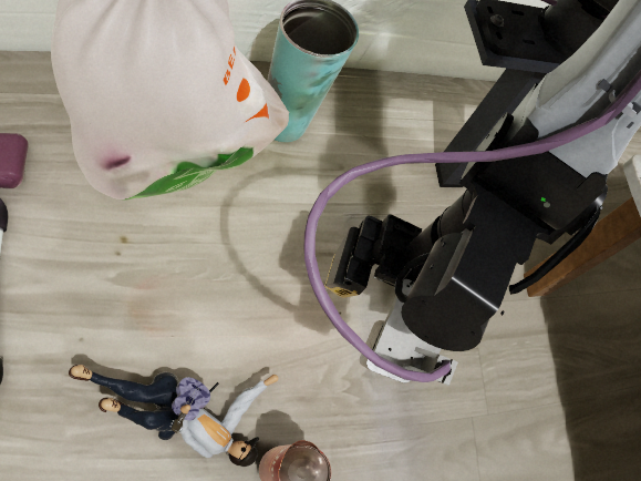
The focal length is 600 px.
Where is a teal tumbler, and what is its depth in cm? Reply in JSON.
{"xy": [332, 49], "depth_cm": 73.7}
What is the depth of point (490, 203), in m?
0.385
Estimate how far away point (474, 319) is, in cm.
34.8
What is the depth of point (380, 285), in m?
0.750
